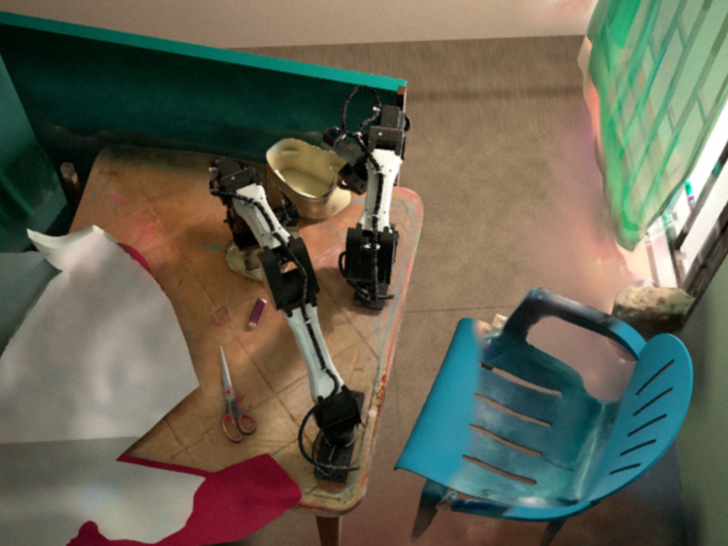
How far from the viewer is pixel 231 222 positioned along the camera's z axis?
91.62 inches

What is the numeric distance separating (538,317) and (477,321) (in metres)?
0.166

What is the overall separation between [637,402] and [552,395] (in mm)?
266

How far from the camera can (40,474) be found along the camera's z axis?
87.41 inches

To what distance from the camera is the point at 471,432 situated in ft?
8.679

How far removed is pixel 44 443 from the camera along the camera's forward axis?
2284 millimetres

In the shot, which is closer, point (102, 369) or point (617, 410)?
point (102, 369)

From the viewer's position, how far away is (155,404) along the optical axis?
91.46 inches

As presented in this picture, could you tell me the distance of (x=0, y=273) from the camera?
2.357m

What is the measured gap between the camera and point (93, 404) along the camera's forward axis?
231.7cm

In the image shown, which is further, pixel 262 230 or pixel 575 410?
pixel 575 410

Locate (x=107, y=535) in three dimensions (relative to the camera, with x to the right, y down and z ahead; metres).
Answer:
(-0.485, 0.496, 2.110)

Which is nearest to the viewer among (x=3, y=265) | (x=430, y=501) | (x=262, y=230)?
(x=262, y=230)

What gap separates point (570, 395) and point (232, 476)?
902 millimetres

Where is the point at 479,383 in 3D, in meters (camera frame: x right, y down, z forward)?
(0.281, 0.270, 2.701)

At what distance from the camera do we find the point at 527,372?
271.2cm

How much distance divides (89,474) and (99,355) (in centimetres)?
26.7
